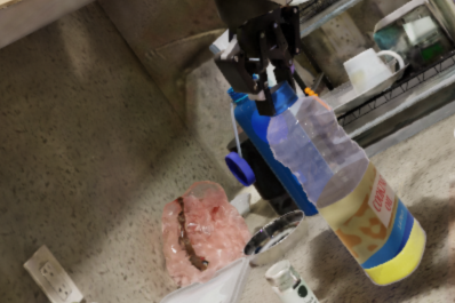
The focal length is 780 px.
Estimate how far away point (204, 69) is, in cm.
190.0
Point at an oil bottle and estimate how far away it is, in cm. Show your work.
Pixel: (326, 178)
Edges: (286, 109), (409, 274)
Span in the image = √((409 - 286)² + (274 - 109)²) = 206 px
Actual span ≈ 24.9 cm
Depth = focal length × actual span / span in the image = 780 × 24.9 / 206 = 94.3 cm
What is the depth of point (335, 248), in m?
1.25
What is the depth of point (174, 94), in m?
1.95
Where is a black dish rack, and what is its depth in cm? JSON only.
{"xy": [453, 72], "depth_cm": 155.1}
